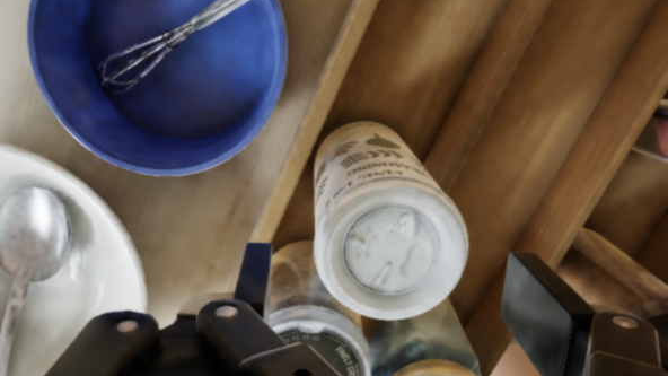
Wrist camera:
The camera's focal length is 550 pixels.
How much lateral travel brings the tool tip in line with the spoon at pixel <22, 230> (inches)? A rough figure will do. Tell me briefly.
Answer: Around 7 in to the left.
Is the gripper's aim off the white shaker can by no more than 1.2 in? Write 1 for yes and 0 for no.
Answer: 1
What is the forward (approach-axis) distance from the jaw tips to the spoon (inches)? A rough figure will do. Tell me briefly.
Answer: 5 in more.
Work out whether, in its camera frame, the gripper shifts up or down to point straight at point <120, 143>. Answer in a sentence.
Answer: Go up to aim at point <120, 143>.
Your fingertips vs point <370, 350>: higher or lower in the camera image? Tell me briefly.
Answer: In the camera image, the fingertips appear higher than point <370, 350>.
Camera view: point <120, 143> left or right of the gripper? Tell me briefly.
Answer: Left, as far as I can tell.
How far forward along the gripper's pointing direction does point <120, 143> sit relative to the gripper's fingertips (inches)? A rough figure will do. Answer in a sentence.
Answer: It's 4 in.
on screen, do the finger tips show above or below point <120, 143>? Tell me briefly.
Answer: In the picture, the finger tips are below point <120, 143>.
